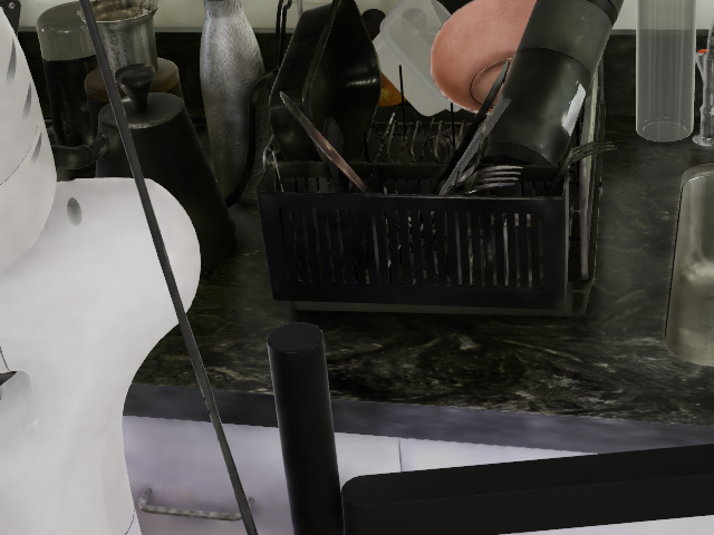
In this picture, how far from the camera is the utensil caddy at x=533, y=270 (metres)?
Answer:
1.19m
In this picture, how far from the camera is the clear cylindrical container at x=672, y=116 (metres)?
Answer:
1.56m
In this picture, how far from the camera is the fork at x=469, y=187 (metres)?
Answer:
1.16m
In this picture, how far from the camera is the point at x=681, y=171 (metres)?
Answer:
1.52m
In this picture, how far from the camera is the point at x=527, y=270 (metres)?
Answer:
1.20m
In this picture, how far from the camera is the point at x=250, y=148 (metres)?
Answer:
1.49m
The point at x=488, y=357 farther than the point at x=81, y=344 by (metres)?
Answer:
0.40m
